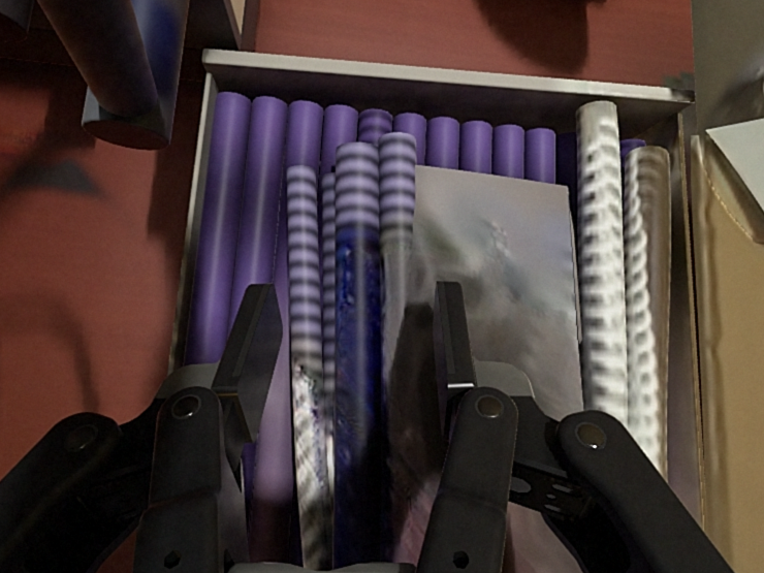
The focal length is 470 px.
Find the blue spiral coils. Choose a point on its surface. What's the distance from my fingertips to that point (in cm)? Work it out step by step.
Where the fingertips would meet: at (356, 299), depth: about 13.9 cm
Blue spiral coils: at (361, 503), depth: about 14.7 cm
Forward = object depth - fingertip depth = 14.7 - 13.9 = 0.8 cm
Right of the fingertips: about 0.1 cm
Down from the fingertips: about 6.5 cm
Straight-line distance = sqrt(forward^2 + right^2 + down^2) = sqrt(0.8^2 + 0.1^2 + 6.5^2) = 6.5 cm
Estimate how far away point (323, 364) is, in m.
0.17
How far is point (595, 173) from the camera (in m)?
0.18
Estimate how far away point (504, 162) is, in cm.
19.8
